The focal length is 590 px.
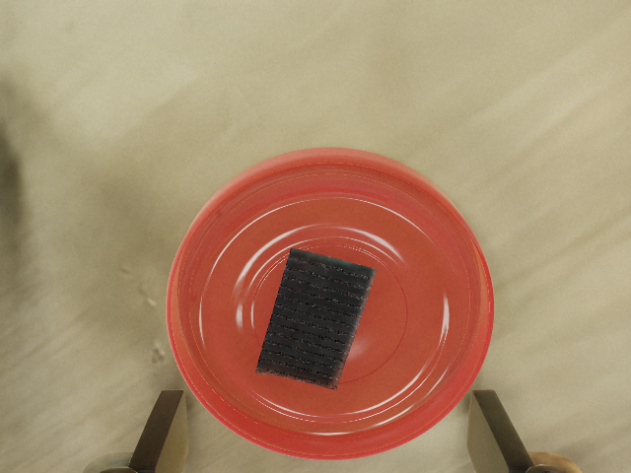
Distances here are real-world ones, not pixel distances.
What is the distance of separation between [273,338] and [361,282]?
1.19 inches

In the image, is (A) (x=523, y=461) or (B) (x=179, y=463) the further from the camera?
(B) (x=179, y=463)

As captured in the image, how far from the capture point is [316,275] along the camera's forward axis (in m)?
0.16

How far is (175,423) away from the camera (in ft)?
0.54

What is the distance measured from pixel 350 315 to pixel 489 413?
4.8cm

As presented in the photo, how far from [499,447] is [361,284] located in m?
0.06

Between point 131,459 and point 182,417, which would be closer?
point 131,459

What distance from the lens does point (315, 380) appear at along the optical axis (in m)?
0.17

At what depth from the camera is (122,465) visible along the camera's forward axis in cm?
14.7

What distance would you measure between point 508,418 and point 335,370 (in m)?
0.05

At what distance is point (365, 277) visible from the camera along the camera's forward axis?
6.31 inches

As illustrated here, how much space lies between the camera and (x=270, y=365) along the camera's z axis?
0.17 m

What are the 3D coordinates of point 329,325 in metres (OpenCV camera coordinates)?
(0.004, 0.025, 0.165)

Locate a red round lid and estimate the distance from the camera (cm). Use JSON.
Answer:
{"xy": [292, 274], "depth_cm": 16.1}

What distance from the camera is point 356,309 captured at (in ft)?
0.54

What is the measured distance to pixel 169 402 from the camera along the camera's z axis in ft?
0.56

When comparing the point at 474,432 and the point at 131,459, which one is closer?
the point at 131,459

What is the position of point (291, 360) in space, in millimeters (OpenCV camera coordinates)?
(-7, 36, 169)
